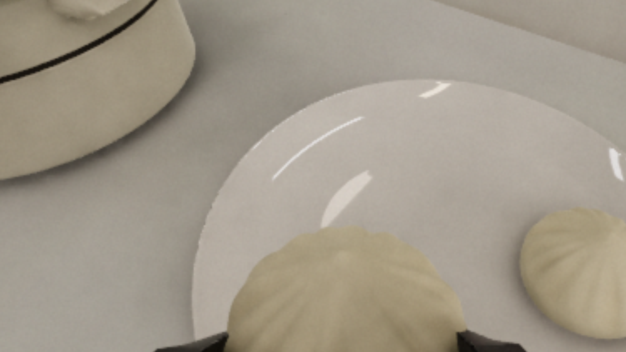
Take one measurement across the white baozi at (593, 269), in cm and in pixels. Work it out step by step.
Actual size: about 7.2 cm
Edges: (568, 329), (617, 217)
Size in pixels = sqrt((617 - 568)^2 + (329 - 217)^2) = 122 px
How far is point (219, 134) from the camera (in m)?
0.371
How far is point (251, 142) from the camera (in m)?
0.363
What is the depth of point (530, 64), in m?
0.440
